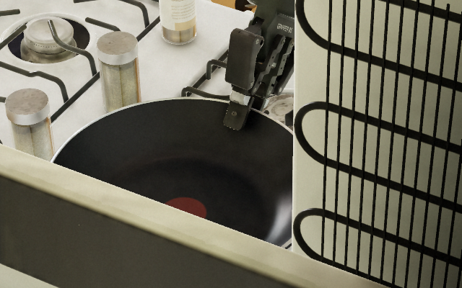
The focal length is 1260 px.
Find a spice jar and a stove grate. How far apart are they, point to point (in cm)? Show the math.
Spice jar: at (176, 14), depth ≈ 148.2 cm
Stove grate: at (88, 85), depth ≈ 145.3 cm
Offset across the image ≈ 13.1 cm
Depth offset = 148.2 - 145.3 = 2.9 cm
Distance = √(offset across the image² + depth offset²) = √(13.1² + 2.9²) = 13.4 cm
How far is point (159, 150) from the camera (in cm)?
131.0
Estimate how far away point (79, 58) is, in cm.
153.3
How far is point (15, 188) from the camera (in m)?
0.908
